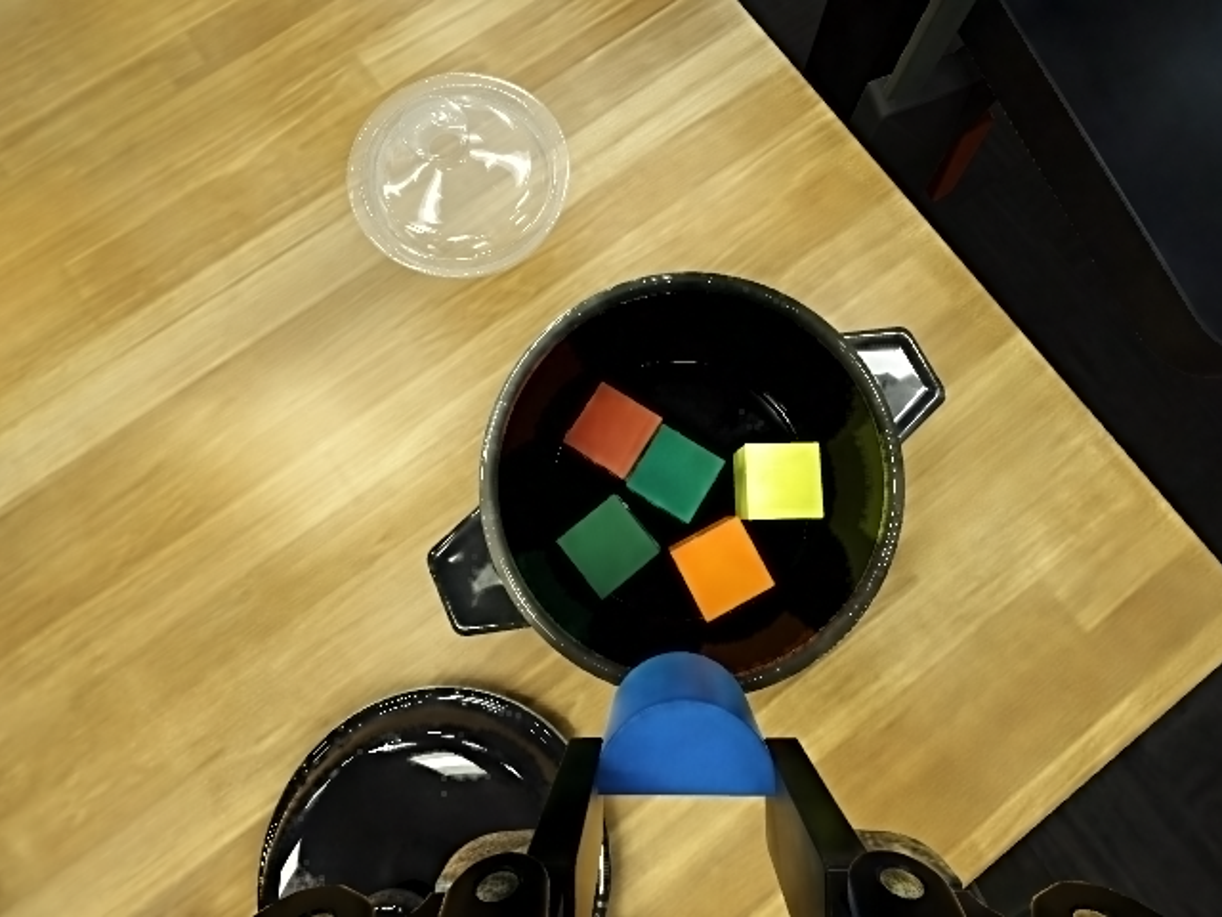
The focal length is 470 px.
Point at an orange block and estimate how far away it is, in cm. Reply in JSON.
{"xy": [716, 560], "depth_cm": 15.7}
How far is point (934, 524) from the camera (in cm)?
19.1
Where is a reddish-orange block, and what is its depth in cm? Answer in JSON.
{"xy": [613, 434], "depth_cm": 16.2}
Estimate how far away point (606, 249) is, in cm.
20.5
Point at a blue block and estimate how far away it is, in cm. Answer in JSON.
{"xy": [707, 744], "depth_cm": 9.0}
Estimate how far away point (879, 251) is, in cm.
20.5
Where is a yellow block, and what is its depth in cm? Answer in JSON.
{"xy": [766, 484], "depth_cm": 16.0}
